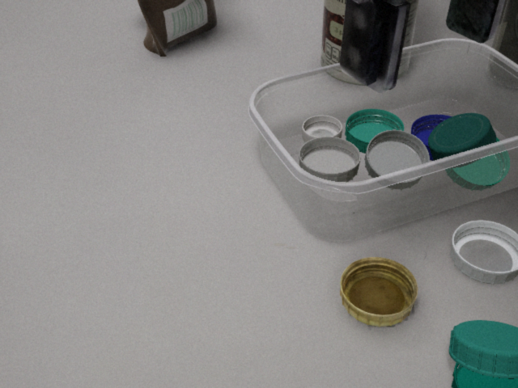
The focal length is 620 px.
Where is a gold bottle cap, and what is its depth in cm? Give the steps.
Pixel: (393, 293)
Edges: (339, 291), (417, 291)
Size in pixels = 417 - 339 = 78 px
Real size: about 4.1 cm
Distance = focal length * real size / size in pixels = 620 * 4.1 / 78 = 32.6 cm
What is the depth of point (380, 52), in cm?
23.3
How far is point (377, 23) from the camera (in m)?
0.222
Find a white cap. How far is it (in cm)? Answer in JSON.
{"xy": [489, 259], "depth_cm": 35.6}
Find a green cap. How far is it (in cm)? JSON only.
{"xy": [477, 343], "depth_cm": 28.5}
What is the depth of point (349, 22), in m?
0.230
